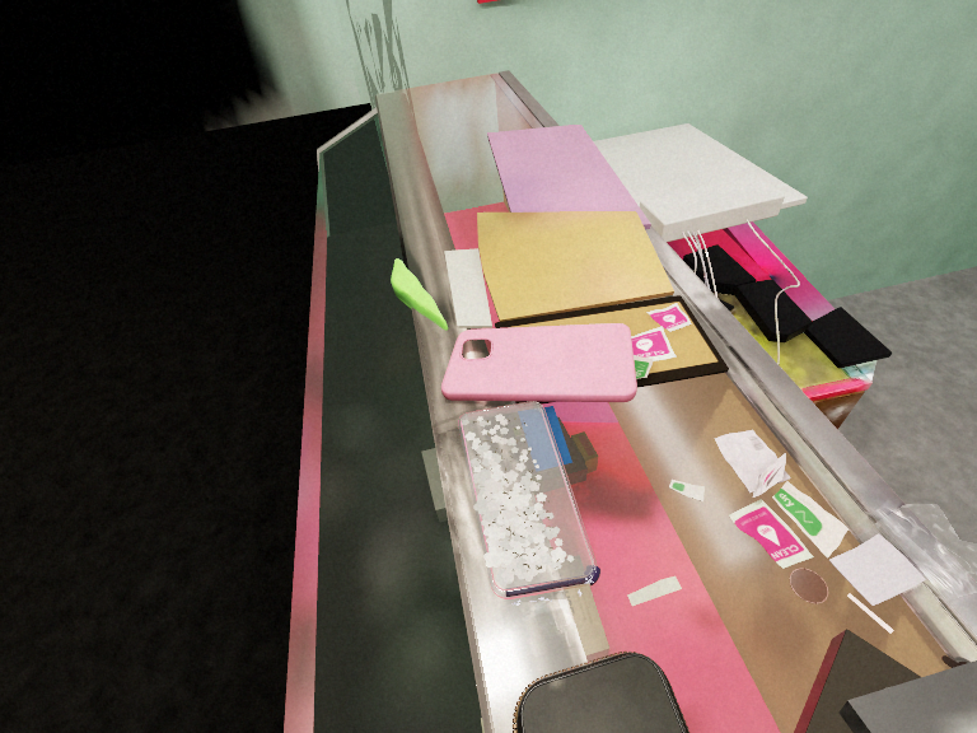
A ruler laid along the pink phone case at pixel x=562, y=354 would read about 15.3 centimeters.
Looking through the camera, the tan card at pixel x=597, y=262 is about 49.6 centimeters away.
A gripper closing on the clear floral phone case at pixel x=548, y=538 needs an opening of about 6.5 centimeters.
